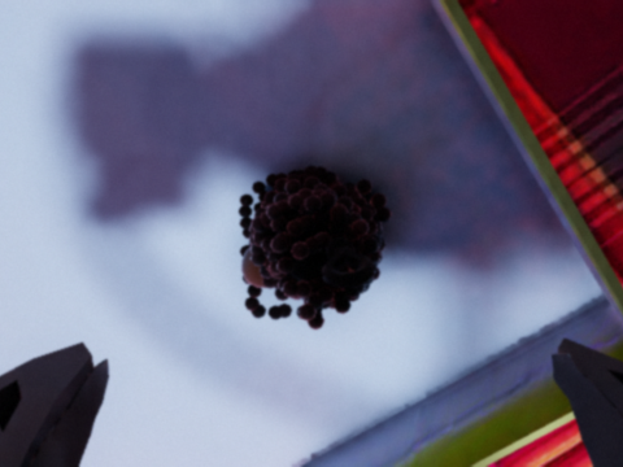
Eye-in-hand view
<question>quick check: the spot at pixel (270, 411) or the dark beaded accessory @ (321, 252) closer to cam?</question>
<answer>the dark beaded accessory @ (321, 252)</answer>
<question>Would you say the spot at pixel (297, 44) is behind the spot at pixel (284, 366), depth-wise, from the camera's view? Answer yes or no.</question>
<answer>no</answer>
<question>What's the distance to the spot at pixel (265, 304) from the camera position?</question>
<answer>22.6 centimetres</answer>
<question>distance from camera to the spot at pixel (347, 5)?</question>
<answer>19.8 centimetres</answer>
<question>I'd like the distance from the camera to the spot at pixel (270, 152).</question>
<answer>21.1 centimetres</answer>
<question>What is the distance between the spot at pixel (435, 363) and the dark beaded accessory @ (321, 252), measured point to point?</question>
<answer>5.0 centimetres</answer>
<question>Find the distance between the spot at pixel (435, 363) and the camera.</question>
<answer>23.3 centimetres</answer>
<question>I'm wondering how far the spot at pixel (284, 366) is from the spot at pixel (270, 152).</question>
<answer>5.5 centimetres</answer>
